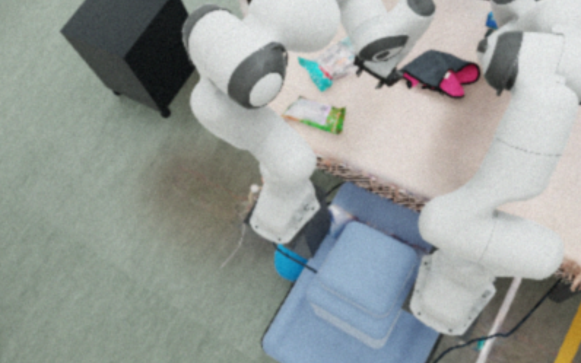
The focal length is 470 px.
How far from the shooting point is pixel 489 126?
56.46 inches

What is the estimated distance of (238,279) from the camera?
6.780ft

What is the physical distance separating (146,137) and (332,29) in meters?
1.807

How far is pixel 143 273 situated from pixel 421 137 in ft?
4.592

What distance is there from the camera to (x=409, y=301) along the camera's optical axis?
4.059 feet

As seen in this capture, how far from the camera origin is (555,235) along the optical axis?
2.954ft

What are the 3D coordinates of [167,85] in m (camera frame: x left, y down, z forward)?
(0.633, -0.489, 2.346)

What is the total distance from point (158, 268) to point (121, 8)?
1230 mm

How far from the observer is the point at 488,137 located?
1.419 meters

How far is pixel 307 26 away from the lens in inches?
32.05

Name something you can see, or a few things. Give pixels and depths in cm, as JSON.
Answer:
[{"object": "green snack bag", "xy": [324, 118], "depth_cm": 149.8}]

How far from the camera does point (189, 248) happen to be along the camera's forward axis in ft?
7.089

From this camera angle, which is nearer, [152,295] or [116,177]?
[152,295]

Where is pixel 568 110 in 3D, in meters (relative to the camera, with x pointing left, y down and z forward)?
(-0.442, -0.114, 0.805)

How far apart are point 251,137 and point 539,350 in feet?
4.879

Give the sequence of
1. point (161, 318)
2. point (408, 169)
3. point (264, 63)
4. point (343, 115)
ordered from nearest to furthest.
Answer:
1. point (264, 63)
2. point (408, 169)
3. point (343, 115)
4. point (161, 318)

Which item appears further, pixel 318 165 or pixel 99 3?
pixel 99 3

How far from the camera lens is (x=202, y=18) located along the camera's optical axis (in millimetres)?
797
